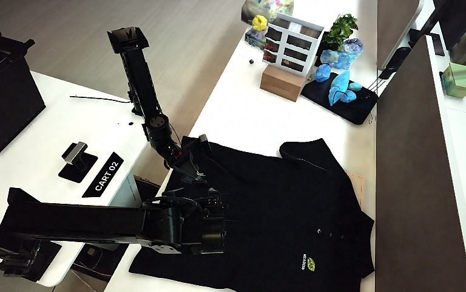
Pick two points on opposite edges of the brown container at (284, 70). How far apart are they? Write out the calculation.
Actual size ≈ 17.9 cm
Edges: (268, 64), (307, 79)
Size in the image = √((307 − 268)² + (79 − 64)²) = 42 px
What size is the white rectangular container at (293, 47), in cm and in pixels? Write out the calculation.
Actual size ≈ 21.3 cm
Edges: (267, 34), (316, 52)
Size in the image = √((316 − 267)² + (52 − 34)²) = 52 px
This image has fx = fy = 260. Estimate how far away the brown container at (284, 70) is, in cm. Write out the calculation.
Distance from the camera = focal length × actual size ÷ size in the image = 260 × 17.9 ÷ 42 = 110.8 cm
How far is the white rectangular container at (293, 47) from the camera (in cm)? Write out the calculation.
Distance from the camera = focal length × actual size ÷ size in the image = 260 × 21.3 ÷ 52 = 106.5 cm
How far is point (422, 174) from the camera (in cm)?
66.0
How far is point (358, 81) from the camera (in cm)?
124.5
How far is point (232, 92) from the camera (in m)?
1.152
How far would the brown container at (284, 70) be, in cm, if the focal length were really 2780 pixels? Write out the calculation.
Distance from the camera = focal length × actual size ÷ size in the image = 2780 × 17.9 ÷ 42 = 1184.8 cm
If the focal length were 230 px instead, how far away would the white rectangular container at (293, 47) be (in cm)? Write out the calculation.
Distance from the camera = focal length × actual size ÷ size in the image = 230 × 21.3 ÷ 52 = 94.2 cm
